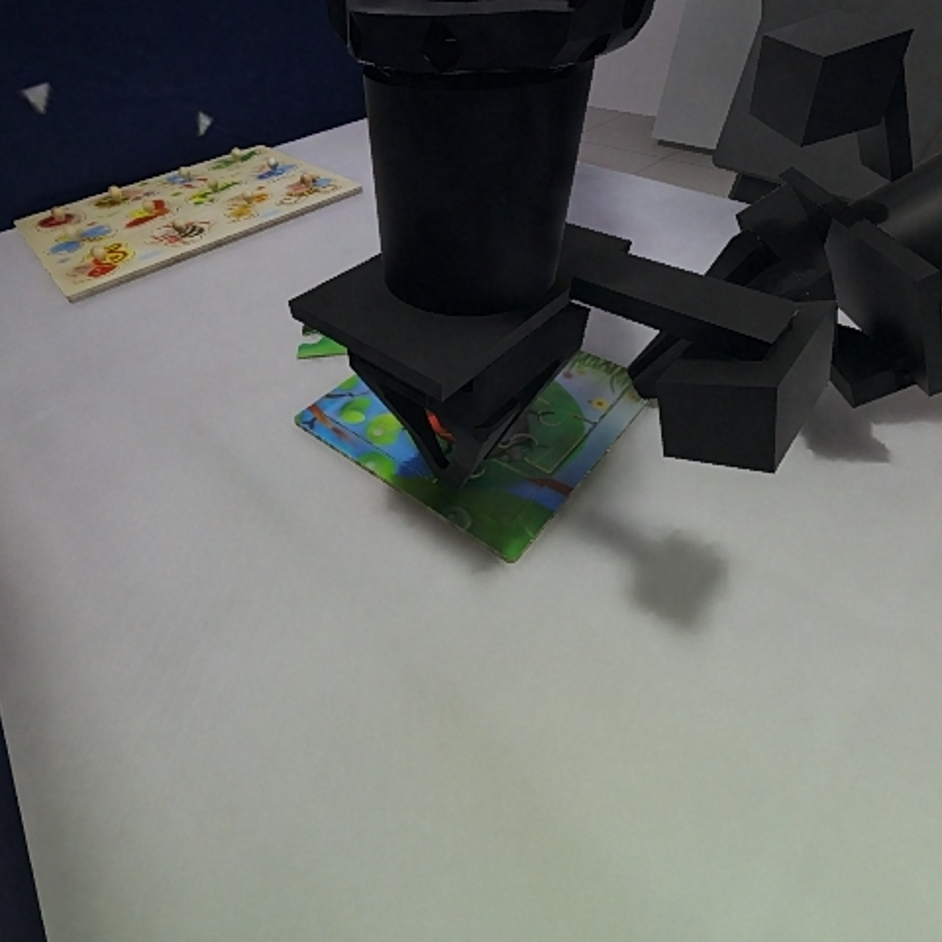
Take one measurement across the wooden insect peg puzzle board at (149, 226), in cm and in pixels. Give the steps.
Actual size ≈ 29.6 cm
Opposite edges: (42, 262), (323, 169)
Size in the image = √((323 − 42)² + (262 − 169)²) = 296 px
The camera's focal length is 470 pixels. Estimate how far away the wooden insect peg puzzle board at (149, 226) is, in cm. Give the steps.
Distance from the camera = focal length × actual size ÷ size in the image = 470 × 29.6 ÷ 296 = 47.0 cm
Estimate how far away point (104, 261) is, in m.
0.420
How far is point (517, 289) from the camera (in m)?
0.137
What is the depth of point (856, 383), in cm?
19.9
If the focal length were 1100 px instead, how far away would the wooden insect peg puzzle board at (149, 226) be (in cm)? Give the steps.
Distance from the camera = focal length × actual size ÷ size in the image = 1100 × 29.6 ÷ 296 = 110.0 cm
